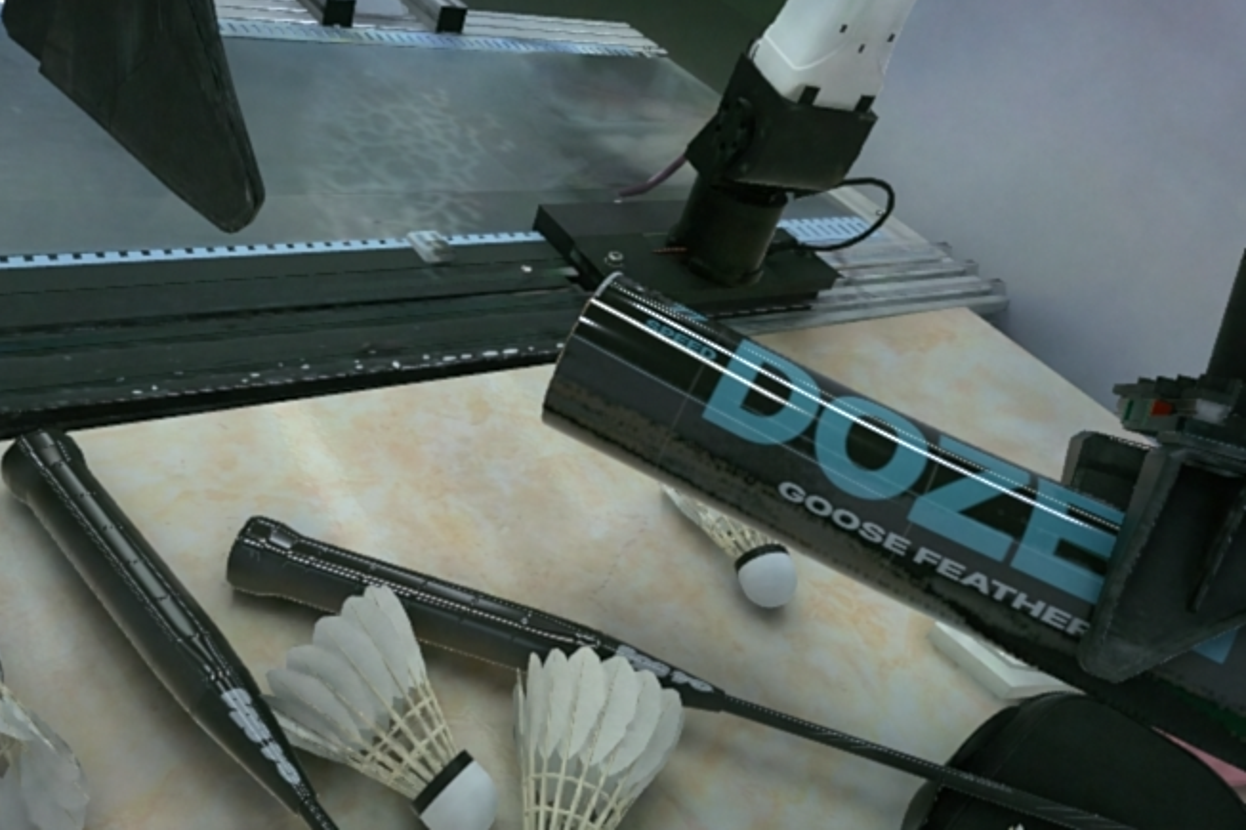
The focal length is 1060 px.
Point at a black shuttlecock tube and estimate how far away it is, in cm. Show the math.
Position in the image: (937, 556)
Edge pixels: (886, 596), (963, 439)
Span in pixels = √((963 − 886)² + (596 − 439)²) = 175 px
Actual span ≈ 6.2 cm
Distance = focal length × actual span / span in pixels = 1060 × 6.2 / 175 = 37.6 cm
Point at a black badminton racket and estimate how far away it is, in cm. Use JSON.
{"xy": [456, 617], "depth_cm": 41.6}
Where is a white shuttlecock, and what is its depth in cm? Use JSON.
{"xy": [374, 632], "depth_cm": 36.9}
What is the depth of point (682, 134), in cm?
100.0
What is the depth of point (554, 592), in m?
0.480
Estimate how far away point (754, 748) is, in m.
0.436
